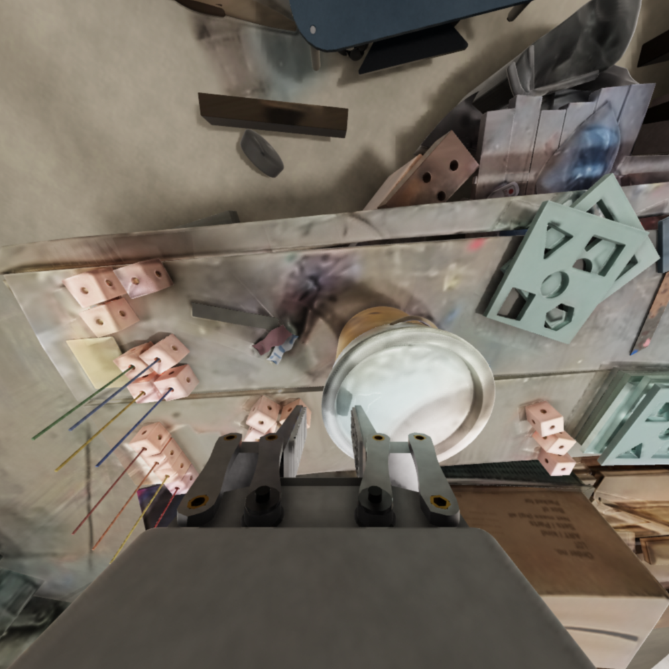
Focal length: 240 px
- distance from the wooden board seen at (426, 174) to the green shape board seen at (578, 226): 342 millimetres.
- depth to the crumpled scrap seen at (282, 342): 286 millimetres.
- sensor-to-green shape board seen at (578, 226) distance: 235 millimetres.
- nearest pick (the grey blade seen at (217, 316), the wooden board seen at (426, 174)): The grey blade.
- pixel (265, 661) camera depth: 36 millimetres.
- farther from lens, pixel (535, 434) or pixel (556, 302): Pixel (535, 434).
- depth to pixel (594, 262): 257 millimetres.
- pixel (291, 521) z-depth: 73 millimetres.
